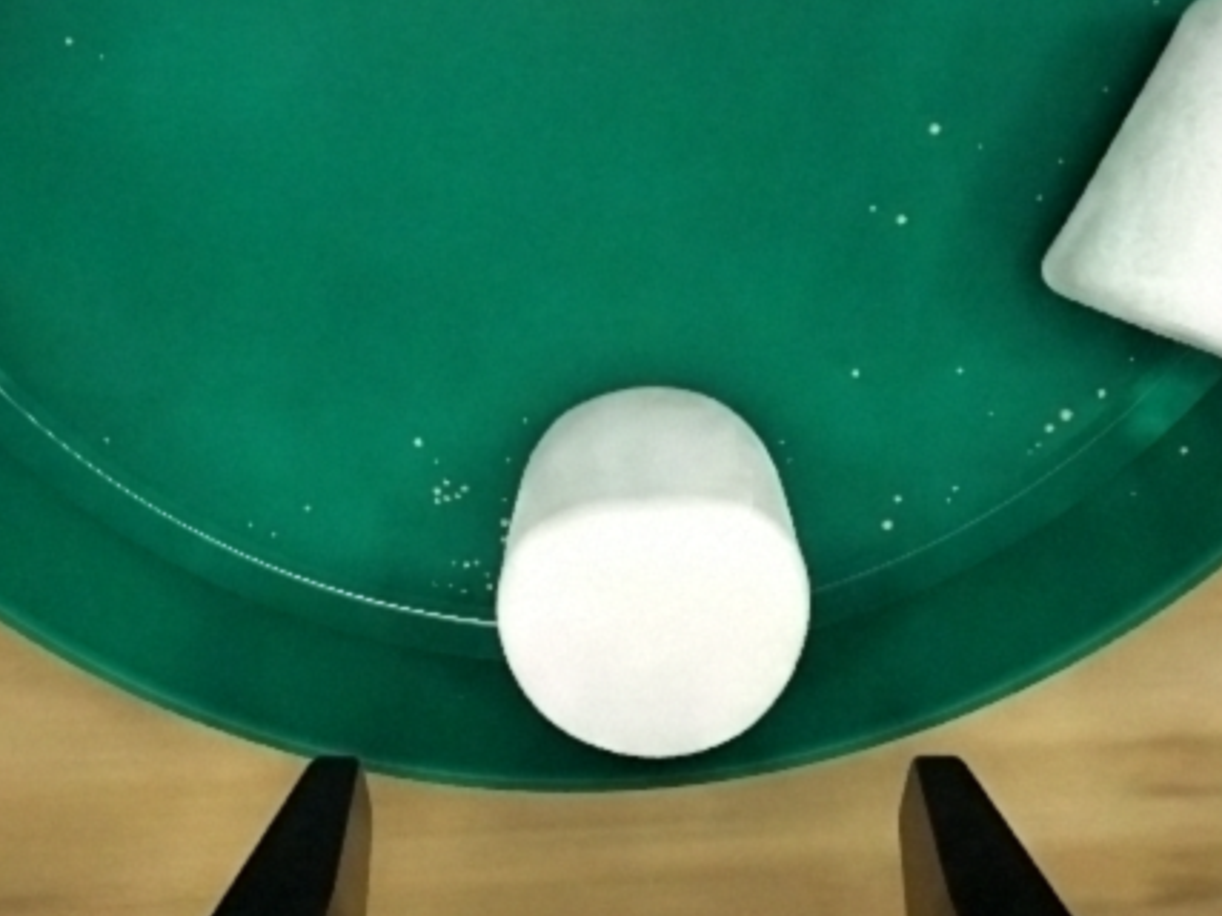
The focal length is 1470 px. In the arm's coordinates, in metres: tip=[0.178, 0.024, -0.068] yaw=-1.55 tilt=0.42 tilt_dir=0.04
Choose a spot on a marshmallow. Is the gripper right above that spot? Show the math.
Marshmallow: pixel (631, 496)
Going straight down, the gripper lands at: (634, 729)
Gap right in the image: about -0.001 m
Gap up in the image: about 0.023 m
Image right, in the arm's axes = (cos(yaw), sin(yaw)) = (cos(-1.55), sin(-1.55)) = (0.021, -1.000)
Image up, in the arm's axes = (-sin(yaw), cos(yaw)) = (1.000, 0.021)
Move = gap right * image right + gap up * image up = -0.001 * (0.021, -1.000) + 0.023 * (1.000, 0.021) = (0.023, 0.001) m
New position = tip + move = (0.178, 0.024) + (0.023, 0.001) = (0.201, 0.025) m
Length of the move = sqrt(0.023^2 + 0.001^2) = 0.023 m
Lined up (within 0.02 m)? 0.023 >= 0.02, so no
